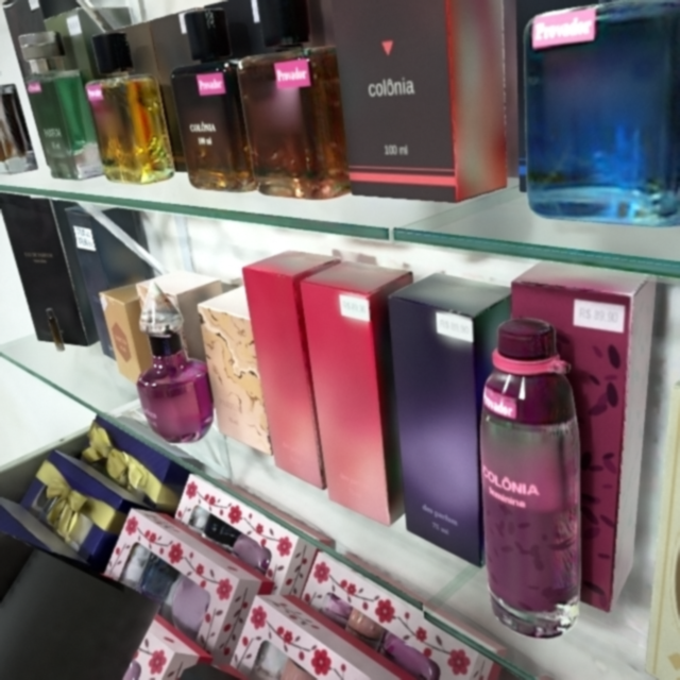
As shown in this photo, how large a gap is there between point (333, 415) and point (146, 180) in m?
0.227

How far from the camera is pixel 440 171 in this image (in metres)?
0.324

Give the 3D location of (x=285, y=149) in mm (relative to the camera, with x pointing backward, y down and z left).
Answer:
(-378, -103, 30)

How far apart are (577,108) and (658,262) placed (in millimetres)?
71

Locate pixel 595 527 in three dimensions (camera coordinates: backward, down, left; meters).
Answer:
(-0.348, 0.094, -0.127)

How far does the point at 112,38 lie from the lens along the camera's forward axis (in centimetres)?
49.3

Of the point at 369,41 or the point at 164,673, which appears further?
the point at 164,673

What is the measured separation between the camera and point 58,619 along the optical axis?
0.186 metres

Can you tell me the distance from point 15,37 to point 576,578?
686 mm

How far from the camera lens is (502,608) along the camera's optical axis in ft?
1.154

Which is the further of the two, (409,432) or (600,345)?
(409,432)

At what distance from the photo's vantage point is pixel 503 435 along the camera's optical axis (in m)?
0.313

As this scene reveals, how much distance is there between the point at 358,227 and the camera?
1.013 feet

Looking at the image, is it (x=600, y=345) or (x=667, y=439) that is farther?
(x=600, y=345)

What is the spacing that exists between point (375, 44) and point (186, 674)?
0.286 meters

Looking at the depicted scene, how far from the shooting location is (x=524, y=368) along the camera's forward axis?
30.1 cm

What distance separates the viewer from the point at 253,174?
0.408 metres
